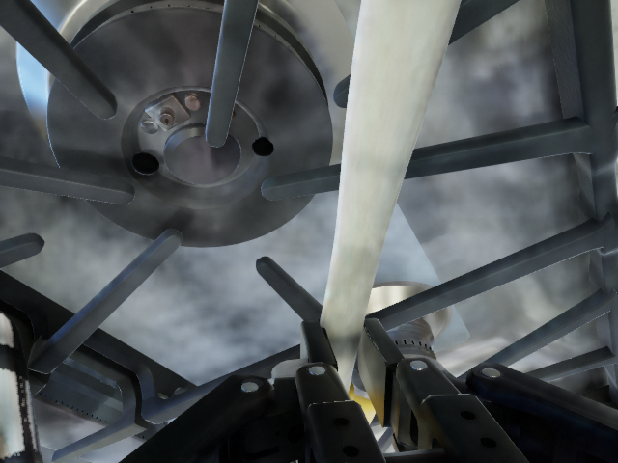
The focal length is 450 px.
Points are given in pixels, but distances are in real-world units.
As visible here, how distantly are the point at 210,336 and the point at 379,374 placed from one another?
9.21 inches

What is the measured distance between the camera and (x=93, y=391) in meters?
0.339

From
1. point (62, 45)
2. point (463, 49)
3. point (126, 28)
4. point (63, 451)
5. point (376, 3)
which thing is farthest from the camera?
point (63, 451)

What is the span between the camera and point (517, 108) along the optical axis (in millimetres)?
185

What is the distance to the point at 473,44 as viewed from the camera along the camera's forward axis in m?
0.172

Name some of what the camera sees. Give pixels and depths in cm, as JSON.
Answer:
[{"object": "spatula", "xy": [387, 66], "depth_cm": 9.6}, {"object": "stove grates", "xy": [568, 30], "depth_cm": 14.0}]

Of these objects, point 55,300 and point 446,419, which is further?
point 55,300

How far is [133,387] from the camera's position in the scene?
281 millimetres

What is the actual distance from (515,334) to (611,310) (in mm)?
137

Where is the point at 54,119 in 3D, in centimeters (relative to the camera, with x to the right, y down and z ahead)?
(-9.6, -4.3, 17.1)

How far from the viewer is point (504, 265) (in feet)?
0.694

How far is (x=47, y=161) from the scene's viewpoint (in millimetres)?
229

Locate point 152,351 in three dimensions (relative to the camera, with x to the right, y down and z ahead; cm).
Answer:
(-12.2, 9.4, 35.3)

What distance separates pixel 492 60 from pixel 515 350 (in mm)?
174

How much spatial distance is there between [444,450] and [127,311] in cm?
27.2

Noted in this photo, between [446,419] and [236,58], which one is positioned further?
[236,58]

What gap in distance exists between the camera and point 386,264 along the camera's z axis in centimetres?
31.7

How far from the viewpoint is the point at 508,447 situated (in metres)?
0.086
